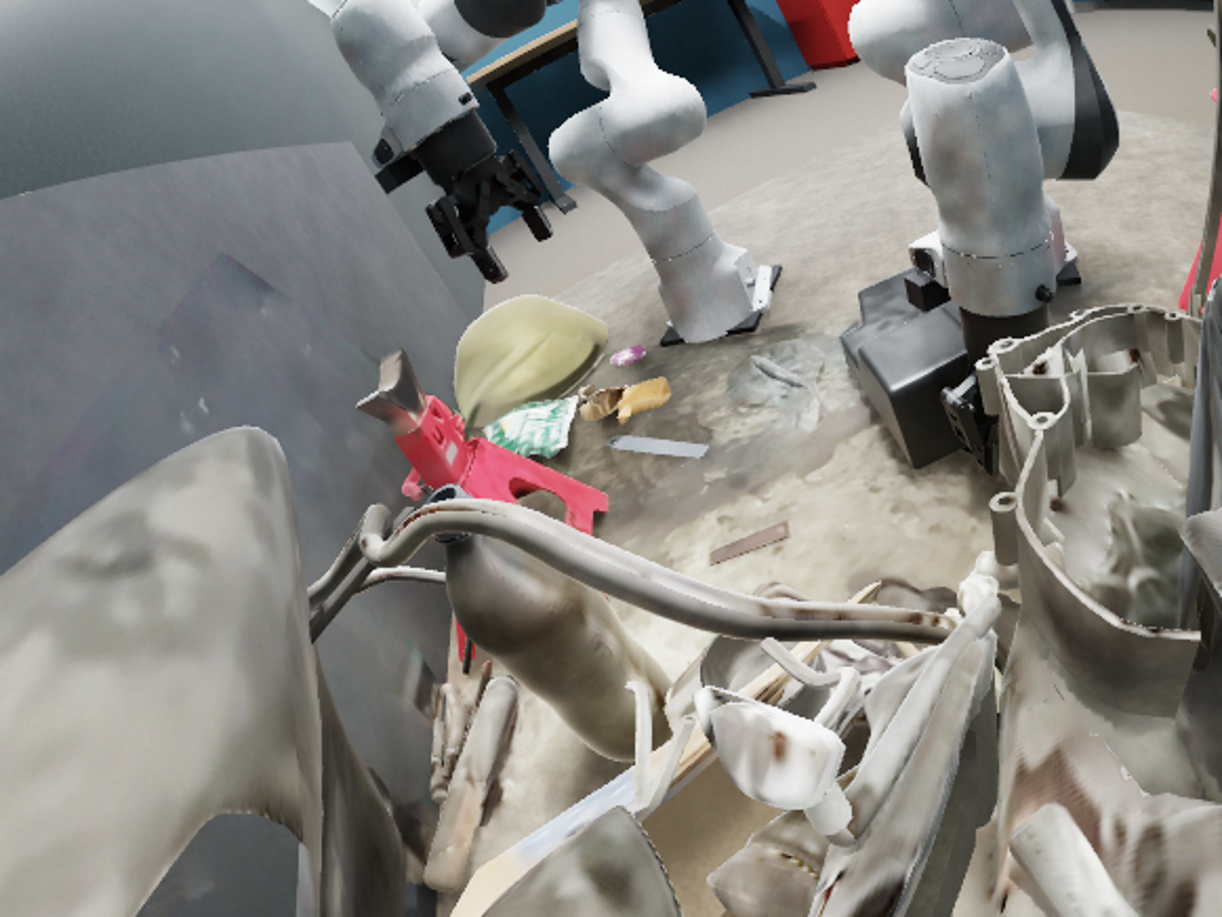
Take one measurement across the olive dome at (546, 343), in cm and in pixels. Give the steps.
True size ≈ 29.7 cm
Edge pixels: (454, 381), (601, 321)
Size in pixels = √((601 − 454)² + (381 − 321)²) = 159 px
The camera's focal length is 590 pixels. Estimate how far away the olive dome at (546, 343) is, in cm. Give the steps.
Distance from the camera = focal length × true size ÷ size in pixels = 590 × 29.7 ÷ 159 = 110.2 cm
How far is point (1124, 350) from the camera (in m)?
0.24
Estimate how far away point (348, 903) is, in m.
0.25
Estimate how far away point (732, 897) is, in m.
0.14
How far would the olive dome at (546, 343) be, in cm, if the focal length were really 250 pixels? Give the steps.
Distance from the camera = focal length × true size ÷ size in pixels = 250 × 29.7 ÷ 159 = 46.7 cm
